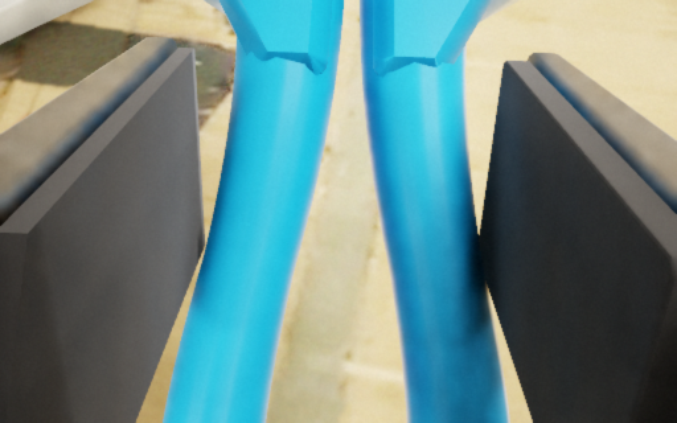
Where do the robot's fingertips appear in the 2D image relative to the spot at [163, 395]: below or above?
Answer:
above
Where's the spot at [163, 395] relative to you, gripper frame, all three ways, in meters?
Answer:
0.043 to the left, then 0.075 down, then 0.039 forward
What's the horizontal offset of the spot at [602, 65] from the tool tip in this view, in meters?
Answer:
0.068 to the right
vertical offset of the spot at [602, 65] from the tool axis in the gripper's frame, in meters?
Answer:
0.012 down
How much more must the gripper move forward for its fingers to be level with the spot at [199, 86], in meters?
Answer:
0.102
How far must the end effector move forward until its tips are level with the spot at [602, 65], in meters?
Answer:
0.097
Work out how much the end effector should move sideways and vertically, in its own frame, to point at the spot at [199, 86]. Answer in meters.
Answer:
0.042 to the left, then 0.019 down
